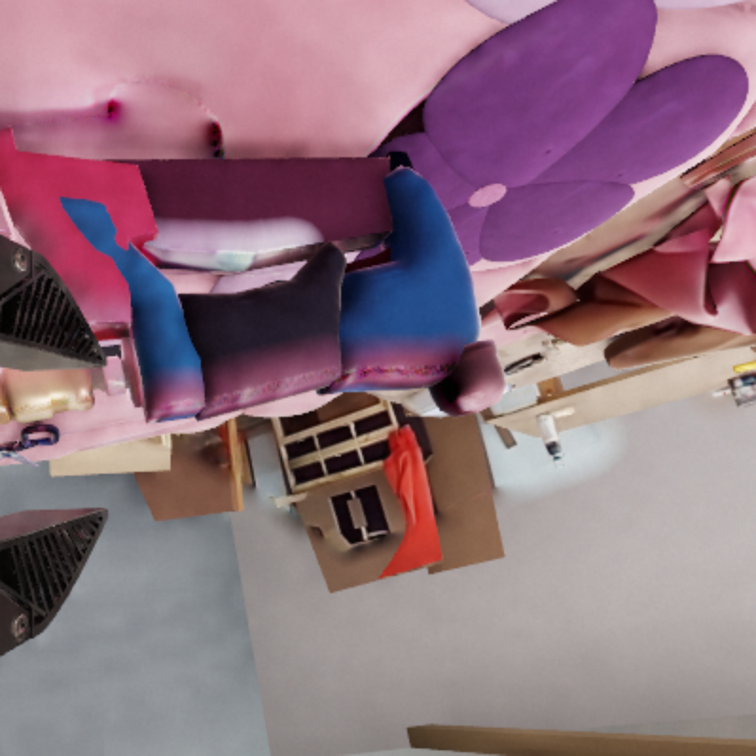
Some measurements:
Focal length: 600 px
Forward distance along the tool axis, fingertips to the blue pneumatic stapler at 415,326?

About 9.0 centimeters

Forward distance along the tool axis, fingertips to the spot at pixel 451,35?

About 5.8 centimeters

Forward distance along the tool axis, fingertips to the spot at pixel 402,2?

About 3.6 centimeters

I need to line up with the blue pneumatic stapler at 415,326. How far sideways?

Right by 11.7 centimeters

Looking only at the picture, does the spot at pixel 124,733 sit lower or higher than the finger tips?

Lower

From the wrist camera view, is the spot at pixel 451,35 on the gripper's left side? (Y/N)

N

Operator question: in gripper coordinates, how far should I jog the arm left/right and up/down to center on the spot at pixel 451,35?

Right by 13.0 centimeters and up by 16.7 centimeters

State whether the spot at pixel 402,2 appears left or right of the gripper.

Right

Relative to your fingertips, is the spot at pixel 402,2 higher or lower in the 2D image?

Higher

